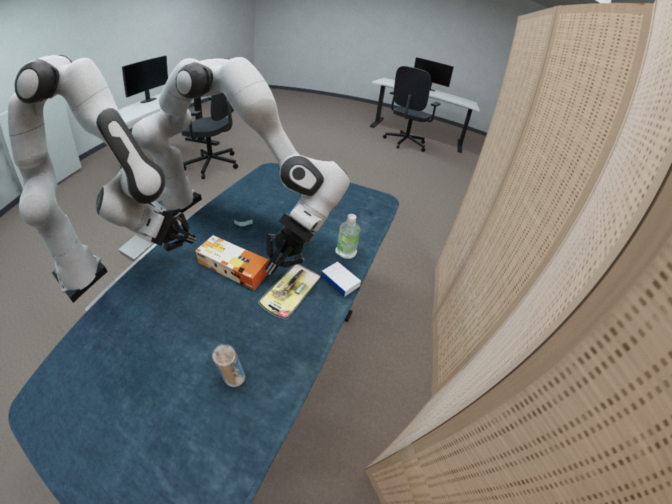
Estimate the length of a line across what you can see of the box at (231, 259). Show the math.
True span ≈ 10.0 cm
Endpoints: (224, 276), (238, 246)
Span in pixels = √((238 - 224)² + (276 - 246)²) = 33 px
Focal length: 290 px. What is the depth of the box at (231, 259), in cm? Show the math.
Depth = focal length × true span / span in pixels = 290 × 10.0 / 33 = 87.9 cm
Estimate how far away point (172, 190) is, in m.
0.983
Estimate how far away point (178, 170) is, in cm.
96.0
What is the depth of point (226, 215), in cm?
106.2
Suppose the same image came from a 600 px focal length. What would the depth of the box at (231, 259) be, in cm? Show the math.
Depth = focal length × true span / span in pixels = 600 × 10.0 / 33 = 181.8 cm
